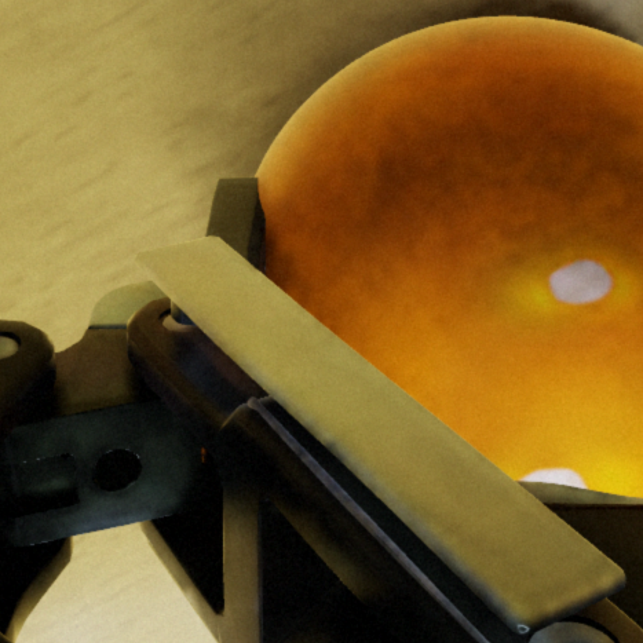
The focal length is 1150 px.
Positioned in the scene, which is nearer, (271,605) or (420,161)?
(271,605)

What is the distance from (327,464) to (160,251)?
34 millimetres

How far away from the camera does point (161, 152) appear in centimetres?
18.2

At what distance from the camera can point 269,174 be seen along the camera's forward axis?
0.493 ft

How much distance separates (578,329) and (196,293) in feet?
0.157

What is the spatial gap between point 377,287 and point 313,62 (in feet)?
0.186

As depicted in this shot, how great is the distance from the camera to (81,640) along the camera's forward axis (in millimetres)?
235

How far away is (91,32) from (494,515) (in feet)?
0.387

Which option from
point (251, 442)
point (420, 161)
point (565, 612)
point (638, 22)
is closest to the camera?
point (565, 612)

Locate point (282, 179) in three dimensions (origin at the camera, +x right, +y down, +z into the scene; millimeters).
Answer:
(-5, -18, 144)

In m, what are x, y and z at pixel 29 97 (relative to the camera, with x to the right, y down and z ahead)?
(-0.046, -0.035, 0.177)

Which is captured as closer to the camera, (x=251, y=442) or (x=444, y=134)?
(x=251, y=442)

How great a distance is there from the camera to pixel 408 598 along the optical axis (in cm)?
8.0

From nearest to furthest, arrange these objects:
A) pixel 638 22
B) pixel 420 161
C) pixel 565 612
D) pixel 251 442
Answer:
pixel 565 612 < pixel 251 442 < pixel 420 161 < pixel 638 22

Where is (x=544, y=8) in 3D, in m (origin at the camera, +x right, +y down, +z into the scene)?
(0.034, -0.047, 0.172)

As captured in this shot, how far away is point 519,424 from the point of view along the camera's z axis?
0.139 m

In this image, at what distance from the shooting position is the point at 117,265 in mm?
192

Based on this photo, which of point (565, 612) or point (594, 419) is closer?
point (565, 612)

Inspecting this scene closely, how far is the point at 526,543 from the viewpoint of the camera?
7.8 cm

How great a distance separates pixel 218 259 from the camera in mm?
114

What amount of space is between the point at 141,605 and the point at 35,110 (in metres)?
0.103

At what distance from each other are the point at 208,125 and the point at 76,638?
0.113 meters

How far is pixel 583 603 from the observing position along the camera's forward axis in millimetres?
74
